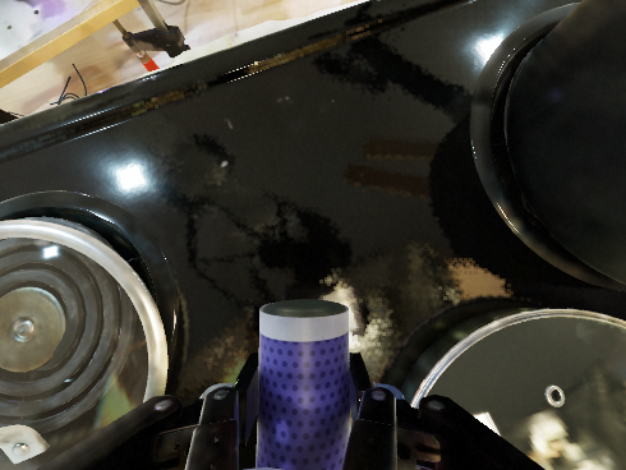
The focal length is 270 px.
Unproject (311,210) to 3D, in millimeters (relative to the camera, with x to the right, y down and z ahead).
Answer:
(-2, -19, 196)

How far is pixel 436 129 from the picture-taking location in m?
0.200

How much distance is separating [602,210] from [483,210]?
6.6 centimetres

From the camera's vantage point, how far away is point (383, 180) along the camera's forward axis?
198 millimetres

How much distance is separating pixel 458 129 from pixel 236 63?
0.176 meters

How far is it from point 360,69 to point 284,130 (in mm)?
79

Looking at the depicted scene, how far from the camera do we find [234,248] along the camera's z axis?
0.195m

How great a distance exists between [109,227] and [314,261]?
0.503ft

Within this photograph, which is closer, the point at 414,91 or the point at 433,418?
the point at 433,418

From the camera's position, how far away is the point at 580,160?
13.1cm

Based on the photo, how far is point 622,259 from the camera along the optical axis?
143 mm

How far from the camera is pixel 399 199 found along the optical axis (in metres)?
0.196

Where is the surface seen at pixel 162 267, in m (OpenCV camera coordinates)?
(-0.105, 0.021, 0.192)

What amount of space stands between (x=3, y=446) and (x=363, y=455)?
215 mm

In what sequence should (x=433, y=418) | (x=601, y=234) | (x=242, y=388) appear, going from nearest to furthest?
(x=433, y=418) < (x=242, y=388) < (x=601, y=234)

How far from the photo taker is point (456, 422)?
86mm

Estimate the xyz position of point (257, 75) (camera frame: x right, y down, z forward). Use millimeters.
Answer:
(-44, -126, 206)

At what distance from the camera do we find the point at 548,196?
0.154 m

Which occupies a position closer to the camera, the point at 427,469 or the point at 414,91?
the point at 427,469

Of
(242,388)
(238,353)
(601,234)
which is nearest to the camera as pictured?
(242,388)

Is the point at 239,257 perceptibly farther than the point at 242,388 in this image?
Yes

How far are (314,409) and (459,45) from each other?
10.55 inches

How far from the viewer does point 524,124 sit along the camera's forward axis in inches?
6.25
